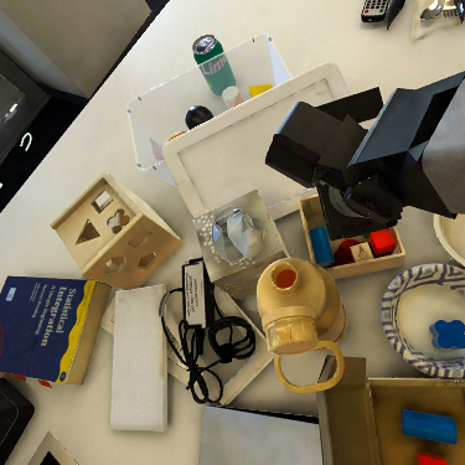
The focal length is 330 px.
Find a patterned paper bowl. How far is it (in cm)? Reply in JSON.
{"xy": [445, 293], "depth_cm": 48.6}
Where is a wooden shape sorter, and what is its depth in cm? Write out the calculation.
Location: (127, 247)
Endpoints: (74, 199), (151, 276)
Size in the image = √((151 - 74)² + (276 - 199)²) = 109 px
True size ≈ 19.6 cm
Distance from the camera = focal length · true size / size in the image = 330 · 19.6 / 109 = 59.3 cm
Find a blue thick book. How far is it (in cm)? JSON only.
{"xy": [34, 330], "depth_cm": 63.2}
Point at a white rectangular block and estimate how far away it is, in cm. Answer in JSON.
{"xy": [146, 341], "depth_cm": 56.7}
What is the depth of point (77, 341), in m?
0.59
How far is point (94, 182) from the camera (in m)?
0.59
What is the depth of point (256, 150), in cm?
58.4
